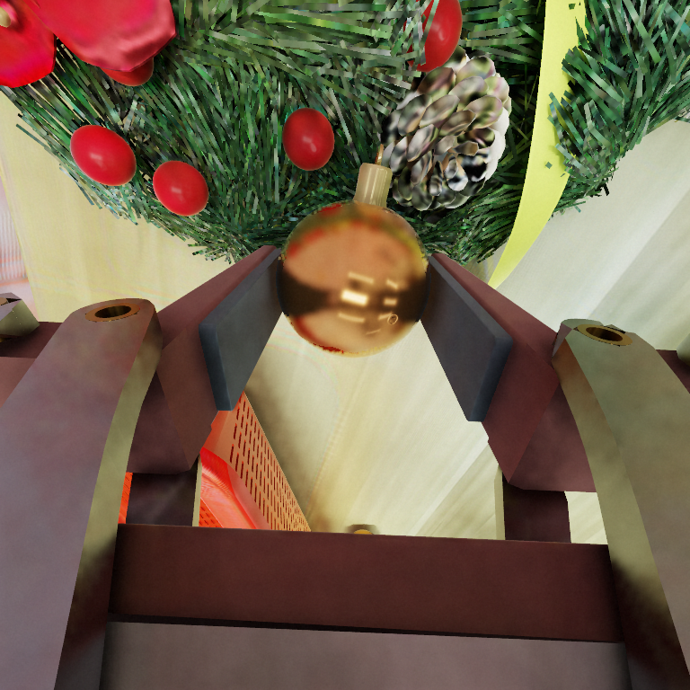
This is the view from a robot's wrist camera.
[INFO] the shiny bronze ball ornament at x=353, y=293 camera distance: 7.3 cm
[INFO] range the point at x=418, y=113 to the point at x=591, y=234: 14.4 cm
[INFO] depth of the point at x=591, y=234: 16.8 cm
